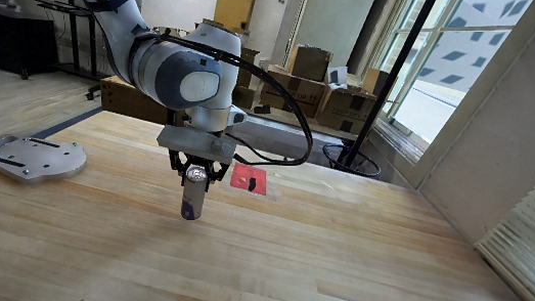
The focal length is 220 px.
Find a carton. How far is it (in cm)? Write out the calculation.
Position in the image: (319, 61)
Endpoints: (290, 57), (328, 66)
Apparent span = √((328 - 290)² + (66 - 57)²) = 39 px
Actual span ≈ 28.5 cm
Depth = focal length · actual span / apparent span = 220 · 28.5 / 39 = 160.8 cm
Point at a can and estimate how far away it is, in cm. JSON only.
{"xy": [191, 203], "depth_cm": 52.4}
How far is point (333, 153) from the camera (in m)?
1.549
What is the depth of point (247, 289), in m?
0.470
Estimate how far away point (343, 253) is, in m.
0.613
